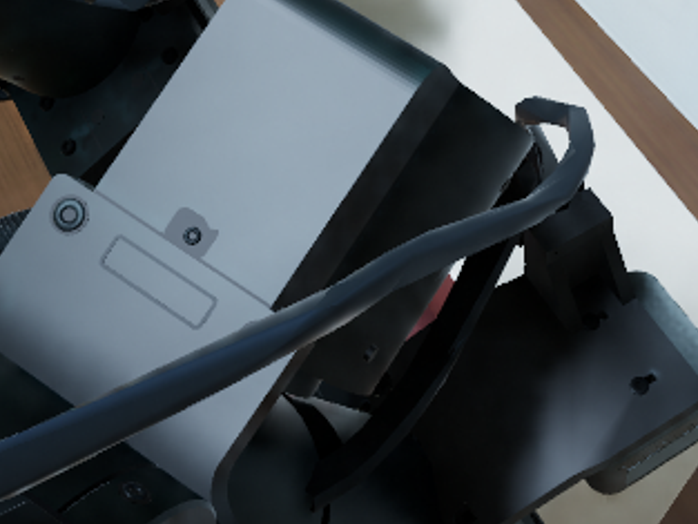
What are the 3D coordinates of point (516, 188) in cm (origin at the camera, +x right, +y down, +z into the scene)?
(3.3, -1.4, 24.1)

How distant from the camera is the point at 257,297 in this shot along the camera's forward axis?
0.196m

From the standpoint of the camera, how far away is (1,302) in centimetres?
20.7

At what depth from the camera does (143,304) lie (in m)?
0.201

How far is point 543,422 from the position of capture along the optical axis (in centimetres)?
28.6

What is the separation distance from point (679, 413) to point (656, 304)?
34mm

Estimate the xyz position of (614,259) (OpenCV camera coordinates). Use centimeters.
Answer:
(6.4, 0.0, 29.3)

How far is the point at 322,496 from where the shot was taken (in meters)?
0.244

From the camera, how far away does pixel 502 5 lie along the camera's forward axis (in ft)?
1.501

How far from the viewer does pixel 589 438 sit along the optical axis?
11.11 inches

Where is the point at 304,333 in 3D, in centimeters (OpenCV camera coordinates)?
(-0.5, 0.9, 15.9)

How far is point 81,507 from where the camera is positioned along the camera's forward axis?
0.495 ft

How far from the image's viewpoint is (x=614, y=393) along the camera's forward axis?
0.287 m
